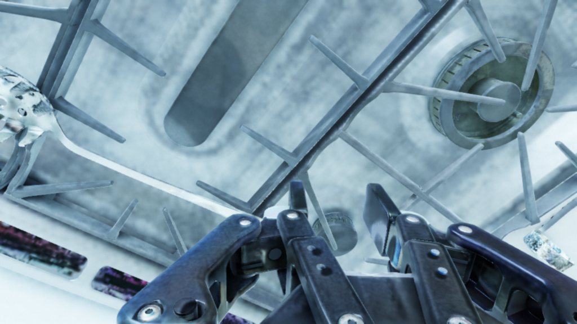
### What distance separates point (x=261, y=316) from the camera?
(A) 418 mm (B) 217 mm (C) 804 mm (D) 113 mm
A

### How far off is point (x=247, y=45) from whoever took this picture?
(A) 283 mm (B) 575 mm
A

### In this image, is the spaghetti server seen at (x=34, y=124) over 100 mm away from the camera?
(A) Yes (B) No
A

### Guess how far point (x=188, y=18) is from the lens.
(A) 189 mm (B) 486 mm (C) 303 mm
C

